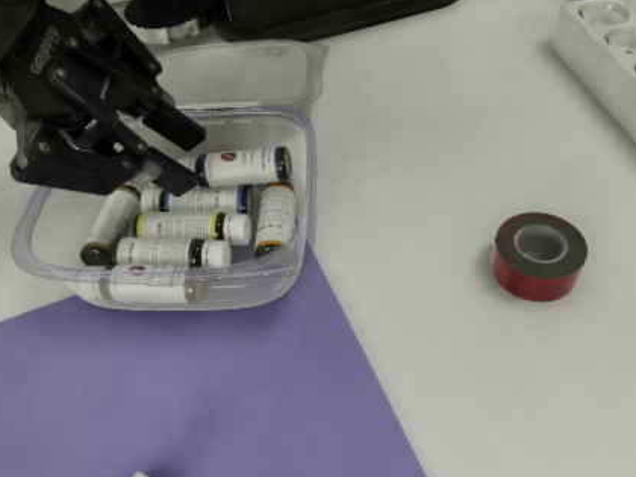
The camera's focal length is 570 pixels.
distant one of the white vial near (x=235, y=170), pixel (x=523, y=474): the white vial near (x=235, y=170)
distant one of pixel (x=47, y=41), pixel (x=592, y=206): pixel (x=592, y=206)
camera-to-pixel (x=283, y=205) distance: 38.6 cm
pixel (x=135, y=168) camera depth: 33.6 cm
